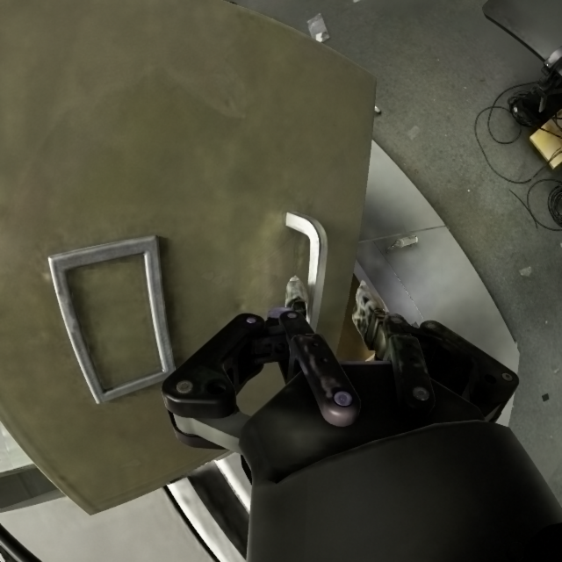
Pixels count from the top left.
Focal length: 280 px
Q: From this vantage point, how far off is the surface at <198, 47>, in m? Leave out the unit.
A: 0.096
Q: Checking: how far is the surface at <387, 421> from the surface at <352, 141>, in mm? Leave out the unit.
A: 199
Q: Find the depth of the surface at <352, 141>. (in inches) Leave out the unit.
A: 7.7
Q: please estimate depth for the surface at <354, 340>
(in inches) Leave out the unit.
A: 17.4
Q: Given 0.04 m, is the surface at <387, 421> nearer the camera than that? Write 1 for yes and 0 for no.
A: 0
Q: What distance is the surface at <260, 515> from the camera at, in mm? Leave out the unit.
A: 42
